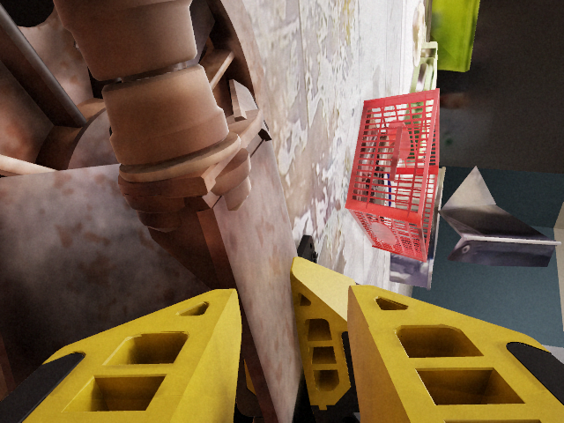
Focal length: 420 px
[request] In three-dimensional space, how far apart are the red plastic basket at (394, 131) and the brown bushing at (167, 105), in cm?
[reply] 90.7 centimeters
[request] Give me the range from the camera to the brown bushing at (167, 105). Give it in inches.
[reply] 4.4 inches
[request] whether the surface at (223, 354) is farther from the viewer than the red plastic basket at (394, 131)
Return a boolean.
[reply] False
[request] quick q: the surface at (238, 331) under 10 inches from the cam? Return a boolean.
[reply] True
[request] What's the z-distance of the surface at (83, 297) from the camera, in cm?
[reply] 17.0 centimeters
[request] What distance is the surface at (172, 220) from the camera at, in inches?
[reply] 4.7 inches
